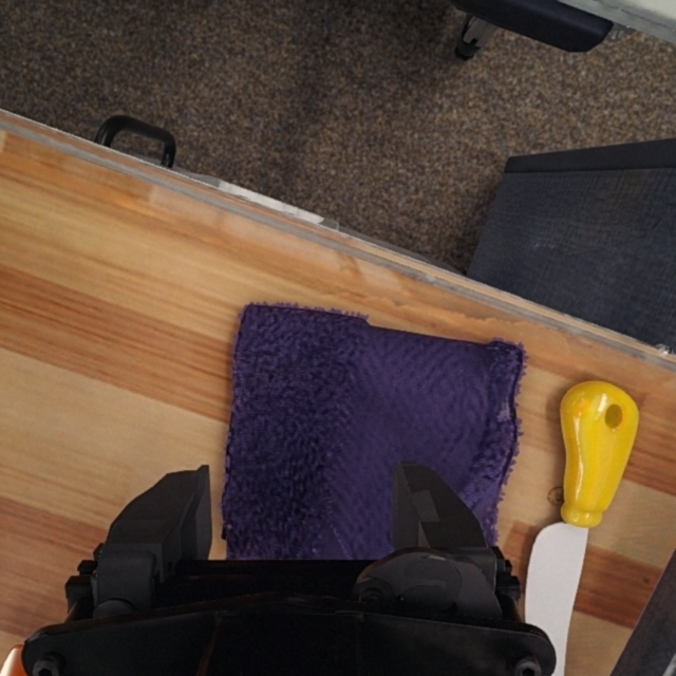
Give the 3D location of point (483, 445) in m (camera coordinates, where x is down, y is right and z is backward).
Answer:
(0.040, 0.054, -0.238)

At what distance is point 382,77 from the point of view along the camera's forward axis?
0.711m

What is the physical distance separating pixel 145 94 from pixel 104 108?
50 millimetres

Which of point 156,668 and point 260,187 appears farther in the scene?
point 260,187

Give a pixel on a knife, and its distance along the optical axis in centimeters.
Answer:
(596, 481), 23.2 centimeters

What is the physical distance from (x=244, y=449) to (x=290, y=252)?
7.3 cm

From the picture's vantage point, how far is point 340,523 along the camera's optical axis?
0.804 ft

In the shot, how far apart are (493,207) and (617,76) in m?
0.194

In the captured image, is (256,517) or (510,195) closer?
(256,517)

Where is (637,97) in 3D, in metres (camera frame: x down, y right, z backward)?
(-0.269, 0.335, -0.714)

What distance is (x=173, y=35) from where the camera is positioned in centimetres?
70.4

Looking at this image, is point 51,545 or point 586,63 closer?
point 51,545

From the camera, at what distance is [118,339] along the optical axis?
0.777ft

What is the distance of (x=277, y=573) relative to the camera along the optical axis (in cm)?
14.4

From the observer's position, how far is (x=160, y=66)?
71.1 centimetres

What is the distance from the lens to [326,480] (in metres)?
0.236

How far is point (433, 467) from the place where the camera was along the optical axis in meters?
0.240

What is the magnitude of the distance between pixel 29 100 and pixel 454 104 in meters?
0.480
